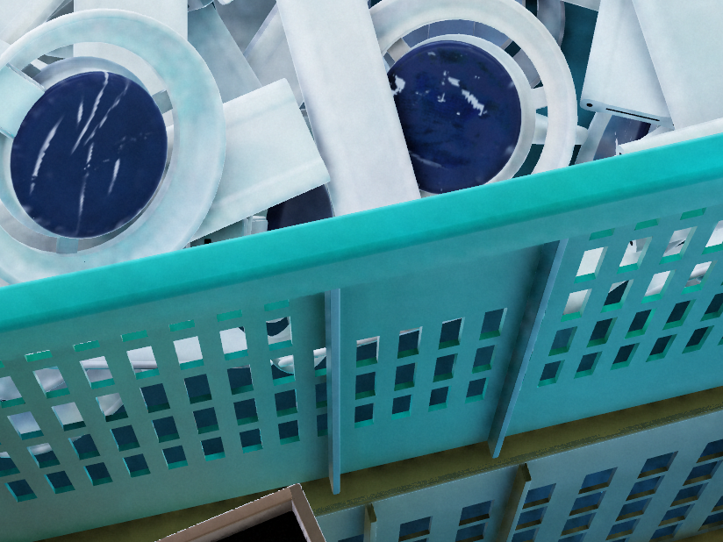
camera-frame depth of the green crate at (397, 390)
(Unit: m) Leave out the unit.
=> 0.993
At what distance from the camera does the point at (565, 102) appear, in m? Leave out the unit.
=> 0.992
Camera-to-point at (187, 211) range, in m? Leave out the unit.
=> 0.942
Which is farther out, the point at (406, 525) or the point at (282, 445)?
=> point at (406, 525)
